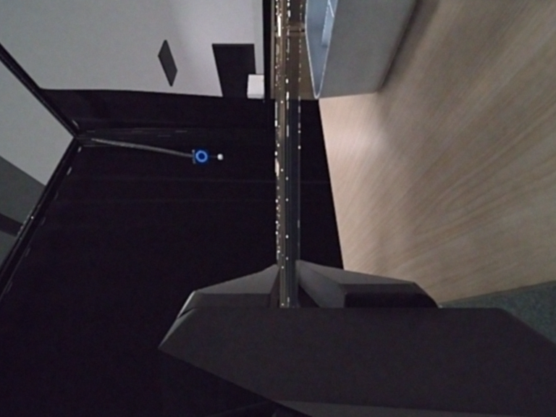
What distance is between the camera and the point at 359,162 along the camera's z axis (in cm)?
38.1

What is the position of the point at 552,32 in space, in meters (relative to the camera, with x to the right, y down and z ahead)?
(0.137, -0.088, 0.120)

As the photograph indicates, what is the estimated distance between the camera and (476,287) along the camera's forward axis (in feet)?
0.543

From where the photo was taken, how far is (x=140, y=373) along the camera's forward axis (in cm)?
105.7

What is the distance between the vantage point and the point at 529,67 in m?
0.131

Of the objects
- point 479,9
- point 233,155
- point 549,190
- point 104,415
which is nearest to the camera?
point 549,190

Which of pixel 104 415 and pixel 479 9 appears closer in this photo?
pixel 479 9

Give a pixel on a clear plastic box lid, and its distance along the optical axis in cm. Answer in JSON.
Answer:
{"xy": [289, 225], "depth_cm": 10.7}

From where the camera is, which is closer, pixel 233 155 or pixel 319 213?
pixel 319 213

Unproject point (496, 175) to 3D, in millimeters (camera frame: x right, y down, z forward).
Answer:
(137, -21, 151)

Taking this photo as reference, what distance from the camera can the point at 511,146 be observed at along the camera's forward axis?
0.463 feet

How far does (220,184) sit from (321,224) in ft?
2.303

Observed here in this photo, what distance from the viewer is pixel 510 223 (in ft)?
0.467

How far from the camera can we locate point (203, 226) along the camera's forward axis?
1393 mm

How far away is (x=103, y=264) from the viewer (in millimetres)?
1257

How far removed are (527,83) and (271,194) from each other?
1438 mm

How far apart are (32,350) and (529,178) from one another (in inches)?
66.93

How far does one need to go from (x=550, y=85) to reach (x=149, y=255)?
1512mm
